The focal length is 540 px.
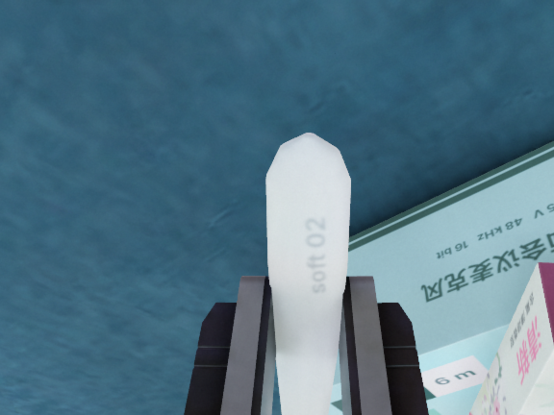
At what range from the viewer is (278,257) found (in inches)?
4.01

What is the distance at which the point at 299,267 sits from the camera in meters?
0.102

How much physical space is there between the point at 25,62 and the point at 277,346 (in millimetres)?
191

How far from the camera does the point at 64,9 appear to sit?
0.746ft

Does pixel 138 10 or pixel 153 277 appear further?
pixel 153 277

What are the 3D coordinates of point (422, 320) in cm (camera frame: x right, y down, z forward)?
(6.4, 5.0, 23.5)

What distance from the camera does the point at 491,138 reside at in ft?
0.836

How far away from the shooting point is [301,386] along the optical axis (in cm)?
12.9

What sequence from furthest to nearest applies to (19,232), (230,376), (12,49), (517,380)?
(19,232)
(12,49)
(517,380)
(230,376)

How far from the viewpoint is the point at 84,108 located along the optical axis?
0.853 feet

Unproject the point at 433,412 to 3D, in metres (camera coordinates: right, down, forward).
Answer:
(0.075, 0.099, 0.257)

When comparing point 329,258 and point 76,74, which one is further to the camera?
point 76,74

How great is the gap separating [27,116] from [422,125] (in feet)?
0.614

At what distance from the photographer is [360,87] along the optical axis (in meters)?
0.241

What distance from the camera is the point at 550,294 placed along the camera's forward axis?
173mm

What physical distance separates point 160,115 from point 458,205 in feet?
0.495

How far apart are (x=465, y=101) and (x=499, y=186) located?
0.046 m
